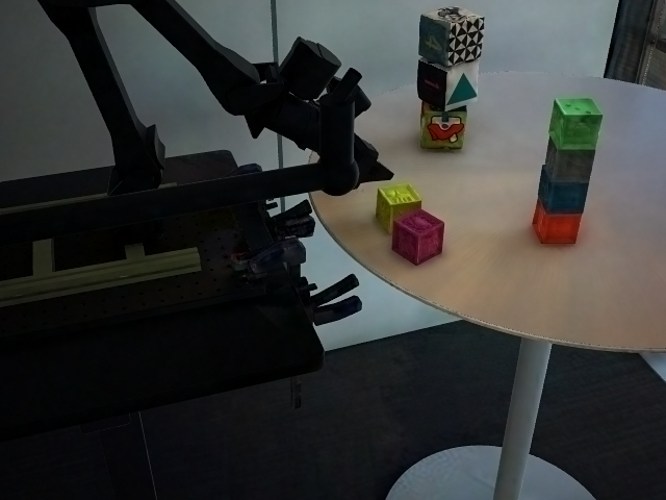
more distant of the dark blue block @ (x=553, y=197) / the patterned toy block @ (x=460, y=42)	The patterned toy block
distance the grey block @ (x=562, y=160) to the green block @ (x=575, y=117)	7.0 centimetres
distance from the red orange block @ (x=556, y=224) to the spot at pixel (x=571, y=306)	15.7 centimetres
depth of the spot at pixel (x=472, y=285)	109.8 centimetres
